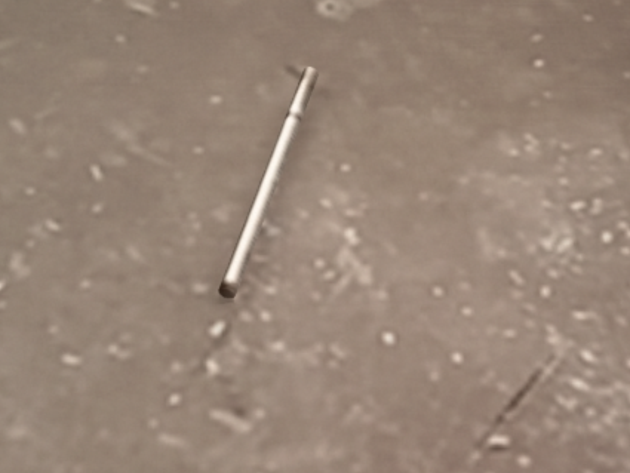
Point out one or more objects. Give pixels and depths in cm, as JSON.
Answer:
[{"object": "steel mandrel", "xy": [233, 266], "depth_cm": 18.2}]

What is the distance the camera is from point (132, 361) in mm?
176

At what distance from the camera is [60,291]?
0.596 ft

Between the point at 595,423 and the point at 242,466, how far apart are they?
0.166ft

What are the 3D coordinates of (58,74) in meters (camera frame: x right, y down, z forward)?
(-0.044, -0.028, 0.206)

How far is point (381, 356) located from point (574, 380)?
28 millimetres

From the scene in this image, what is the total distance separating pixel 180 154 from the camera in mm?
197

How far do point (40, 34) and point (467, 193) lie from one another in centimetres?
7.9

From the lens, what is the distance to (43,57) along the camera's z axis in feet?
0.682

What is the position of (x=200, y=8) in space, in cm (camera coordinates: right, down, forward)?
(-2.0, -4.1, 21.6)

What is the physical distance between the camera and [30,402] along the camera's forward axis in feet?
0.562

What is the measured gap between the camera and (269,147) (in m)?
0.199

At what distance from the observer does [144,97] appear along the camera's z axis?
204mm

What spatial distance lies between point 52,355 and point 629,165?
0.321ft

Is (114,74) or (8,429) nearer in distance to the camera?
(8,429)

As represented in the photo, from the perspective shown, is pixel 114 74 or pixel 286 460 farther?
pixel 114 74

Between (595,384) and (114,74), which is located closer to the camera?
(595,384)

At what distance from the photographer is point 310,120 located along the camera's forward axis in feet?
0.666
